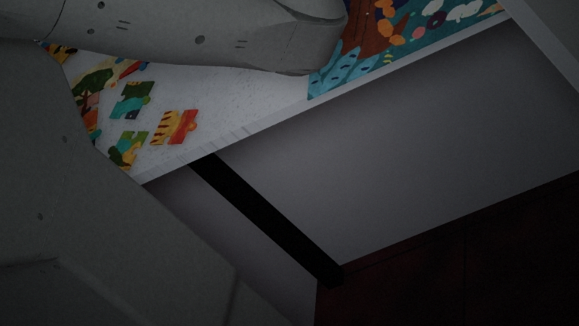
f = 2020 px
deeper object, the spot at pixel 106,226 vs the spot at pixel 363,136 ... the spot at pixel 363,136
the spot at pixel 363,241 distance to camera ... 3.35 metres
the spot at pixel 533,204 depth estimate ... 3.20 metres
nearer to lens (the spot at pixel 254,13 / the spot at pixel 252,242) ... the spot at pixel 254,13
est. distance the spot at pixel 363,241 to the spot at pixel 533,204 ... 0.31 metres
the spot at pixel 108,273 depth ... 2.23 metres
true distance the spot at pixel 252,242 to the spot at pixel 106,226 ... 1.07 metres
